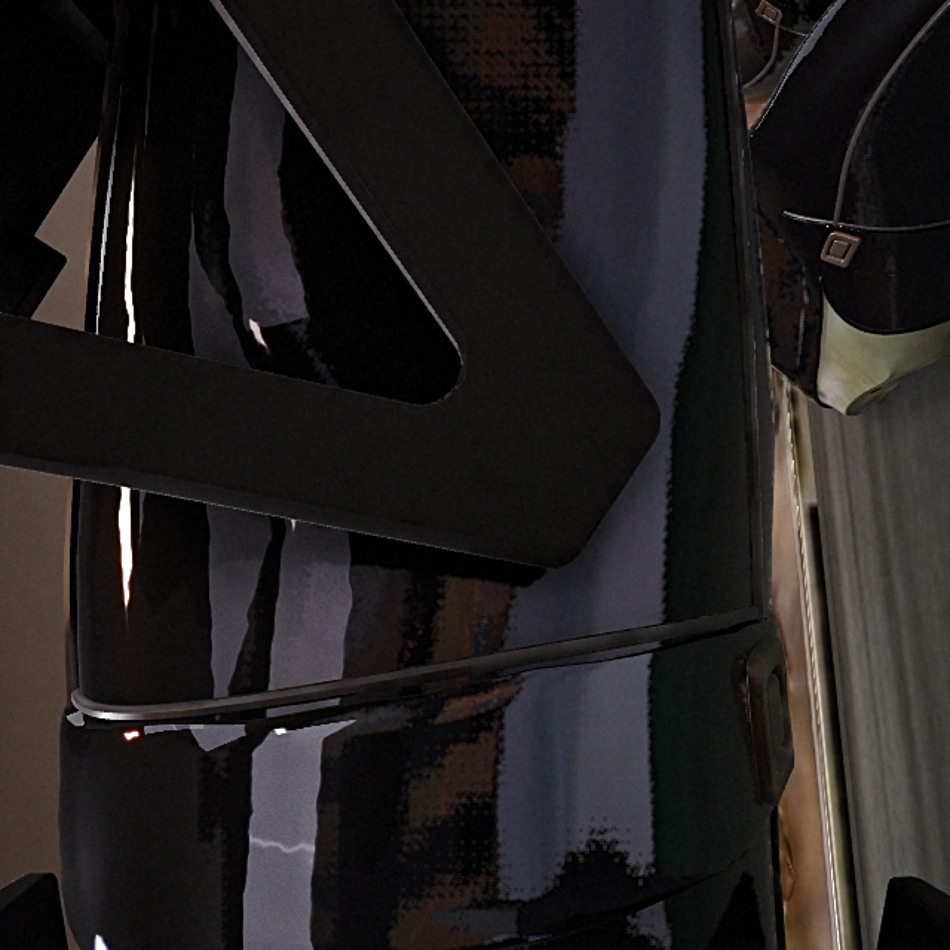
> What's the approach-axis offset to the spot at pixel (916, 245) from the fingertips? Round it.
27cm
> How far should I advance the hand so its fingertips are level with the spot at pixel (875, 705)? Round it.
33cm
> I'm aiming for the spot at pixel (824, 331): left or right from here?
right
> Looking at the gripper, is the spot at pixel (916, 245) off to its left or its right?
right
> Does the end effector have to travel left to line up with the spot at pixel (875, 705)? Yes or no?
no
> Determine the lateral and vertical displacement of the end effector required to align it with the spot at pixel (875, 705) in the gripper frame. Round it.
right by 21cm; down by 17cm
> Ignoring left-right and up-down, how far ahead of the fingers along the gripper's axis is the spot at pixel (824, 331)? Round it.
31cm
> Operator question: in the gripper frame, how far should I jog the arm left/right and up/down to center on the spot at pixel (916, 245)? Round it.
right by 17cm; up by 6cm
